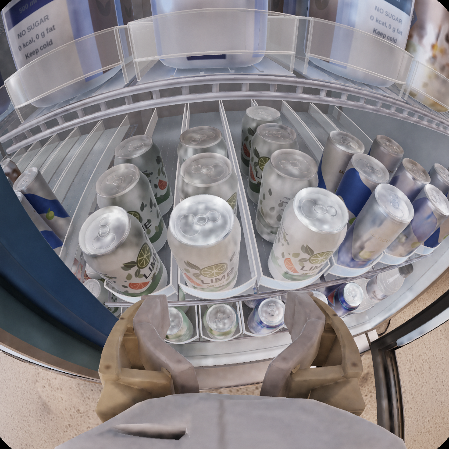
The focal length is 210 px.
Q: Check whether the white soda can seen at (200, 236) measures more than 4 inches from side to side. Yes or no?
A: No.
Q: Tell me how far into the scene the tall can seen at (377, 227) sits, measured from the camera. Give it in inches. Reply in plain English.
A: It's about 6.9 inches away.
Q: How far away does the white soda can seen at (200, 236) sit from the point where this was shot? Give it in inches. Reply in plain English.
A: 6.5 inches.
